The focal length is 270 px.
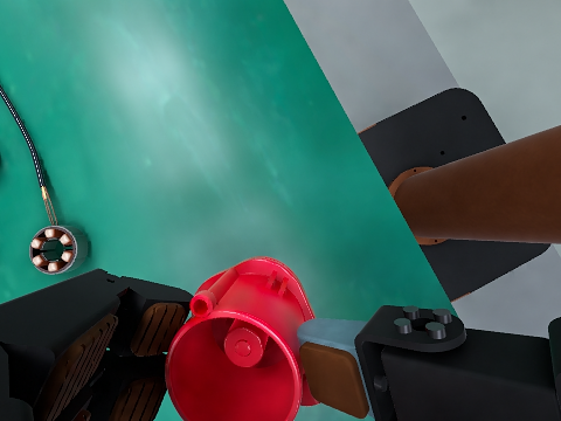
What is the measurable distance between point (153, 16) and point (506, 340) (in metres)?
0.287

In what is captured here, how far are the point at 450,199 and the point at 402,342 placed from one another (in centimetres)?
51.1

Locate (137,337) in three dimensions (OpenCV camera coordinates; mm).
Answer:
(-44, 39, 79)

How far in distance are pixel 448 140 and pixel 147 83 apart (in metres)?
0.746

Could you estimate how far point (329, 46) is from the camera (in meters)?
1.029

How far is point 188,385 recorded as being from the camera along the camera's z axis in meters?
0.093

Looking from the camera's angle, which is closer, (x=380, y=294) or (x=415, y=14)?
(x=380, y=294)

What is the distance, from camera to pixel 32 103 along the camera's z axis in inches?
7.87

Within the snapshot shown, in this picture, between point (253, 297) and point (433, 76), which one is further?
point (433, 76)

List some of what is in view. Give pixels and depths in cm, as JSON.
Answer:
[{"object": "copper coil insert", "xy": [55, 232], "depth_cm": 17.9}]

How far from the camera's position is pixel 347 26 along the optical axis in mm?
1042

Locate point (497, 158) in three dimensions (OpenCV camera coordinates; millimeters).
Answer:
(306, -75, 432)

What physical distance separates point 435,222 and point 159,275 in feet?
1.758

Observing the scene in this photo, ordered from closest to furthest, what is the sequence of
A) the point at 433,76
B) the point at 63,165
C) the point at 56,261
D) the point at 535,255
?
1. the point at 56,261
2. the point at 63,165
3. the point at 535,255
4. the point at 433,76

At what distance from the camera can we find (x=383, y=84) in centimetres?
103.9

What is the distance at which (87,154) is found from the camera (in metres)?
0.202

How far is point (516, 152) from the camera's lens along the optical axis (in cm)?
40.5

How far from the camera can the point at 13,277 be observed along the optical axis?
189mm
